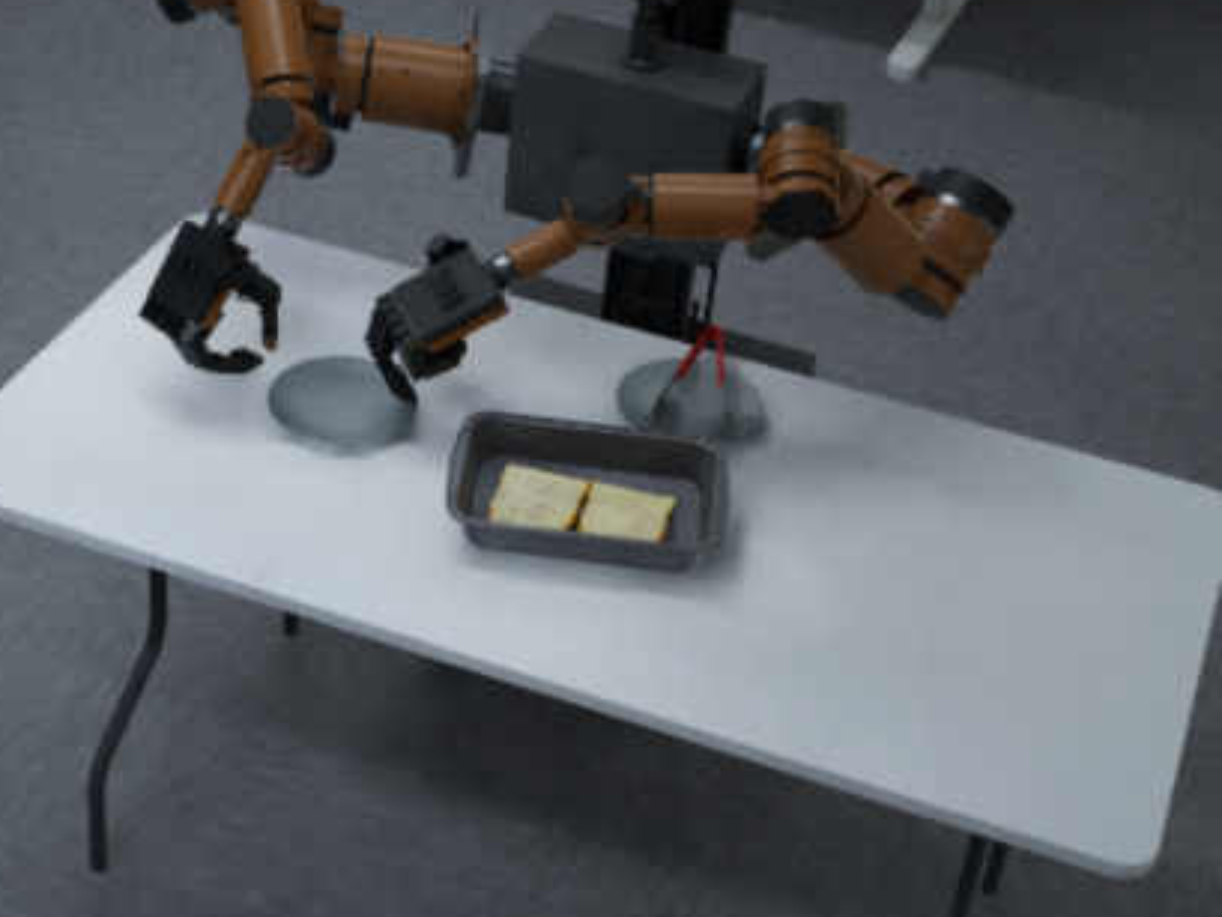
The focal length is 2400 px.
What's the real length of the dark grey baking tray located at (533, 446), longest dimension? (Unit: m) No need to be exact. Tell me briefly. It's 0.4 meters long.
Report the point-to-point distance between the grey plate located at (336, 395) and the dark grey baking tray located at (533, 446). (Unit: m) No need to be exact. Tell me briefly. Around 0.3 meters, point to point.
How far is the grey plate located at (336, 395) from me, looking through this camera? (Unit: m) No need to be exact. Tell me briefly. 3.3 meters from the camera.
